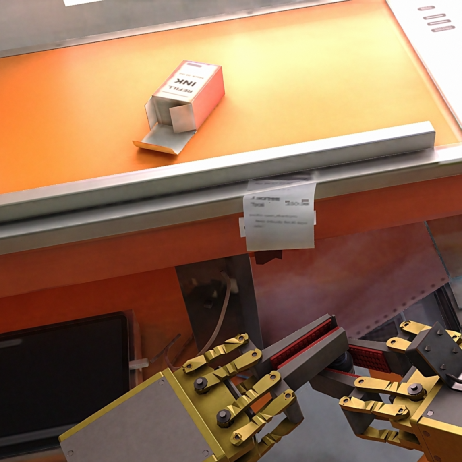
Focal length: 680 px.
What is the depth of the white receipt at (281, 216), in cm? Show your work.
True span ~ 6.4 cm
Endpoints: (238, 218), (315, 215)
Apparent span = sqrt((315 - 238)**2 + (218 - 215)**2) = 77 px
Distance = focal length * true span / apparent span = 680 * 6.4 / 77 = 56.5 cm
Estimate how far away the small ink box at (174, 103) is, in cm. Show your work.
True span ~ 4.9 cm
Endpoints: (157, 89), (201, 124)
Apparent span = sqrt((201 - 157)**2 + (124 - 89)**2) = 56 px
Distance = focal length * true span / apparent span = 680 * 4.9 / 56 = 59.5 cm
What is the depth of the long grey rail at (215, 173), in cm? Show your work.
True span ~ 2.2 cm
Endpoints: (213, 157), (218, 185)
Apparent span = sqrt((218 - 213)**2 + (185 - 157)**2) = 28 px
Distance = focal length * true span / apparent span = 680 * 2.2 / 28 = 53.4 cm
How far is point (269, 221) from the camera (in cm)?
53.7
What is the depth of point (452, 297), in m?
0.720
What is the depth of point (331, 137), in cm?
55.8
